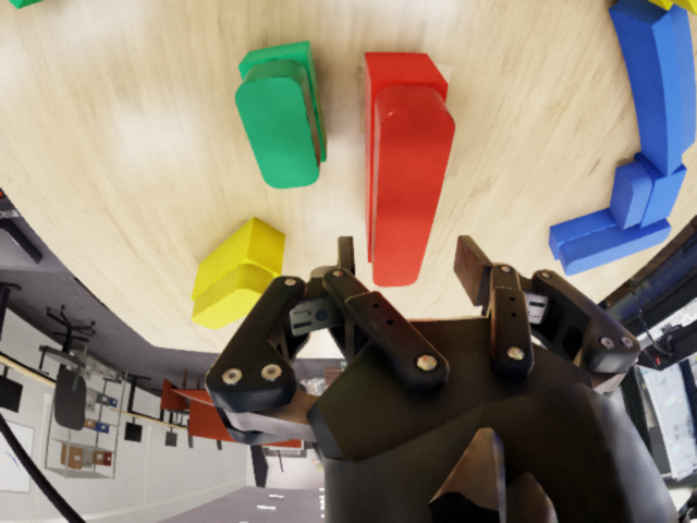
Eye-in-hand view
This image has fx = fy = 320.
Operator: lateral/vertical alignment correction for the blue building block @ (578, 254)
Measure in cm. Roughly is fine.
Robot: 16 cm to the right; 2 cm down
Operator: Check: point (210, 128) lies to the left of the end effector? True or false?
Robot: true
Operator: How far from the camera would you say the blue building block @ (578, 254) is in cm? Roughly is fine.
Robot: 22 cm
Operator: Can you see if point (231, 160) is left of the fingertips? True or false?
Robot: true
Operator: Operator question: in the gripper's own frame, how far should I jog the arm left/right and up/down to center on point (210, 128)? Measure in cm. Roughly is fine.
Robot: 11 cm to the left; 7 cm up
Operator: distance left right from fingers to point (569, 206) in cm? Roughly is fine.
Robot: 16 cm to the right
